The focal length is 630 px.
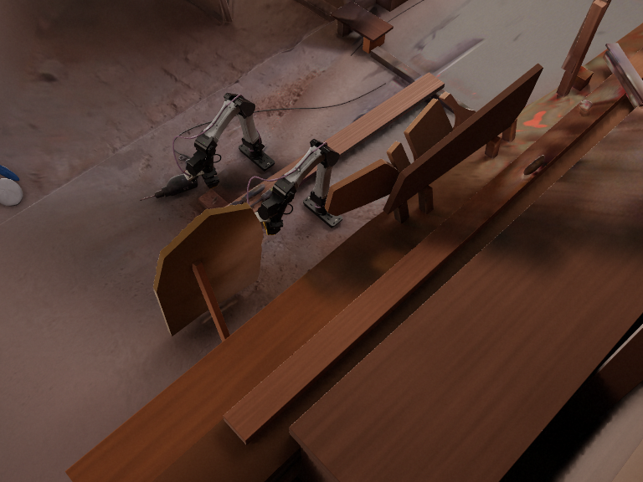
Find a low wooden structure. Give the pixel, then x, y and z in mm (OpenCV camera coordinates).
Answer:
(357, 18), at (197, -1232, 3499)

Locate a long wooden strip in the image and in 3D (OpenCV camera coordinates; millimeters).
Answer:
(389, 107), at (345, -675, 3193)

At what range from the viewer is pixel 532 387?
1927 millimetres

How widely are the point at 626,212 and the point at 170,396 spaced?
172.1 centimetres

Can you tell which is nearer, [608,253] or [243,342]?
[243,342]

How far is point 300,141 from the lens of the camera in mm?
3151

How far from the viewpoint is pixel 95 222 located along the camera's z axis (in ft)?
9.371

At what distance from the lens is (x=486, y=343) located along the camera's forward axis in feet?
6.577

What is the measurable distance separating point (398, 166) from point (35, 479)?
5.543 feet

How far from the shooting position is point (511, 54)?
11.608 feet

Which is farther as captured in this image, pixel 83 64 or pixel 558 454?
pixel 83 64

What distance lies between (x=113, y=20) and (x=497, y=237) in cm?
269.6

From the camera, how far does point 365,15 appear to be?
11.536ft

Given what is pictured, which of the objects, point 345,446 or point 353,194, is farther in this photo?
point 353,194

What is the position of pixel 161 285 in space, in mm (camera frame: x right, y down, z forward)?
(-513, 143, 2020)

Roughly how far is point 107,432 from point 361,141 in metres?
1.716

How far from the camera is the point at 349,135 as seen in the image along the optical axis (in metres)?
3.087

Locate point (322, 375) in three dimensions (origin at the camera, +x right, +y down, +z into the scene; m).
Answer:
(0.004, 0.425, 1.999)

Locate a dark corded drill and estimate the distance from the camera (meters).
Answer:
[175, 183], 2.908 meters

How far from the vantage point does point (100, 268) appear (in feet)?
8.931
